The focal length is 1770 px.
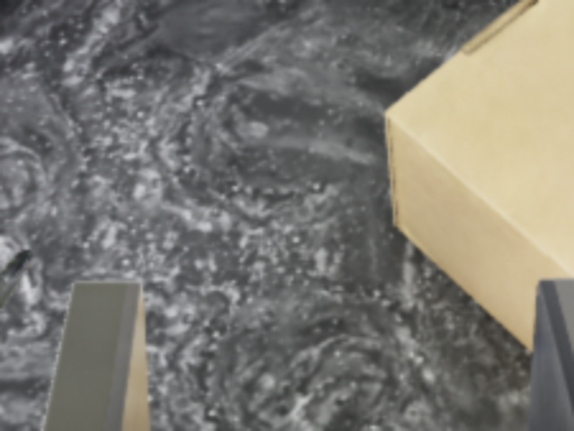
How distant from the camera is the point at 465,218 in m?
0.664

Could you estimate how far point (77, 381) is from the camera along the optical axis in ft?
0.505

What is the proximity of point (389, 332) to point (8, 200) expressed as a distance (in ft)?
0.587

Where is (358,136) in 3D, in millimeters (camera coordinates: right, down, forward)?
(31, -34, 758)

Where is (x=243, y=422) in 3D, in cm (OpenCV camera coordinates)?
(-1.7, 8.1, 69.6)

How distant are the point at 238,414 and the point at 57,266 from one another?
0.107 metres

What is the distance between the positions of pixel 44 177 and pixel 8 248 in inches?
1.46

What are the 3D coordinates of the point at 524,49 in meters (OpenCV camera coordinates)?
(0.090, -0.063, 0.671)

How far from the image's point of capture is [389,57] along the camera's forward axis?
2.550 feet

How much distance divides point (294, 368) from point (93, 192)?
12.5 cm

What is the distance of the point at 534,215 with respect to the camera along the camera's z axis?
0.634 m

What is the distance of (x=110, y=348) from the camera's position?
0.522 feet

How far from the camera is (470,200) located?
2.131 ft

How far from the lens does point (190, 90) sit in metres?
0.782

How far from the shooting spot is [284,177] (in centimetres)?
75.2

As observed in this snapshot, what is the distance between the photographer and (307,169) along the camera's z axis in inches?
29.63
